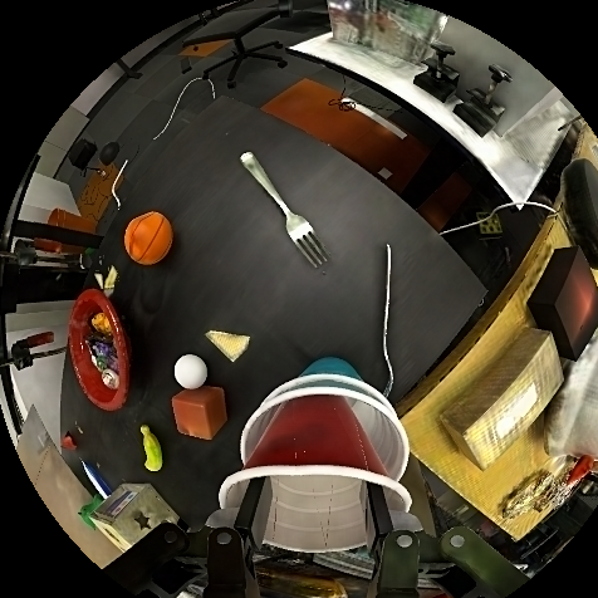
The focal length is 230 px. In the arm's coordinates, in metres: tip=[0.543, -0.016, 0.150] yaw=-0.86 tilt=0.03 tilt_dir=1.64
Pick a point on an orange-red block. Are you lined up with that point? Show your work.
Orange-red block: at (191, 413)
Going straight down, the gripper lands at: (319, 416)
Error right in the picture: about -0.138 m
Error up in the picture: about -0.029 m
Picture right, in the arm's axes = (cos(yaw), sin(yaw)) = (cos(-0.86), sin(-0.86)) = (0.652, -0.758)
Picture up, in the arm's axes = (-sin(yaw), cos(yaw)) = (0.758, 0.652)
Move = error right * picture right + error up * picture up = -0.138 * (0.652, -0.758) + (-0.029) * (0.758, 0.652) = (-0.112, 0.086) m
Goal = tip + move = (0.543, -0.016) + (-0.112, 0.086) = (0.431, 0.070) m
Distance to move = sqrt((-0.112)^2 + 0.086^2) = 0.141 m
Lined up (within 0.02 m)? 0.141 >= 0.02, so no
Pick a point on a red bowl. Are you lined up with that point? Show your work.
Red bowl: at (111, 403)
Going straight down, the gripper lands at: (319, 416)
Error right in the picture: about -0.293 m
Error up in the picture: about -0.045 m (as if seen from straight overhead; perspective puts the point's pixel above the landing spot)
Picture right, in the arm's axes = (cos(yaw), sin(yaw)) = (cos(-0.86), sin(-0.86)) = (0.652, -0.758)
Picture up, in the arm's axes = (-sin(yaw), cos(yaw)) = (0.758, 0.652)
Move = error right * picture right + error up * picture up = -0.293 * (0.652, -0.758) + (-0.045) * (0.758, 0.652) = (-0.225, 0.193) m
Goal = tip + move = (0.543, -0.016) + (-0.225, 0.193) = (0.318, 0.177) m
Distance to move = sqrt((-0.225)^2 + 0.193^2) = 0.296 m
Lined up (within 0.02 m)? 0.296 >= 0.02, so no
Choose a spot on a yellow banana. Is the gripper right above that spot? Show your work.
Yellow banana: at (152, 465)
Going straight down, the gripper lands at: (319, 416)
Error right in the picture: about -0.269 m
Error up in the picture: about -0.161 m
Picture right, in the arm's axes = (cos(yaw), sin(yaw)) = (cos(-0.86), sin(-0.86)) = (0.652, -0.758)
Picture up, in the arm's axes = (-sin(yaw), cos(yaw)) = (0.758, 0.652)
Move = error right * picture right + error up * picture up = -0.269 * (0.652, -0.758) + (-0.161) * (0.758, 0.652) = (-0.297, 0.099) m
Goal = tip + move = (0.543, -0.016) + (-0.297, 0.099) = (0.246, 0.083) m
Distance to move = sqrt((-0.297)^2 + 0.099^2) = 0.313 m
Lined up (within 0.02 m)? 0.313 >= 0.02, so no
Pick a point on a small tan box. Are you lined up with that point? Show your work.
Small tan box: at (494, 406)
Going straight down, the gripper lands at: (319, 416)
Error right in the picture: about 0.174 m
Error up in the picture: about -0.014 m (as if seen from straight overhead; perspective puts the point's pixel above the landing spot)
Picture right, in the arm's axes = (cos(yaw), sin(yaw)) = (cos(-0.86), sin(-0.86)) = (0.652, -0.758)
Picture up, in the arm's axes = (-sin(yaw), cos(yaw)) = (0.758, 0.652)
Move = error right * picture right + error up * picture up = 0.174 * (0.652, -0.758) + (-0.014) * (0.758, 0.652) = (0.103, -0.141) m
Goal = tip + move = (0.543, -0.016) + (0.103, -0.141) = (0.646, -0.157) m
Distance to move = sqrt(0.103^2 + (-0.141)^2) = 0.175 m
Lined up (within 0.02 m)? 0.175 >= 0.02, so no
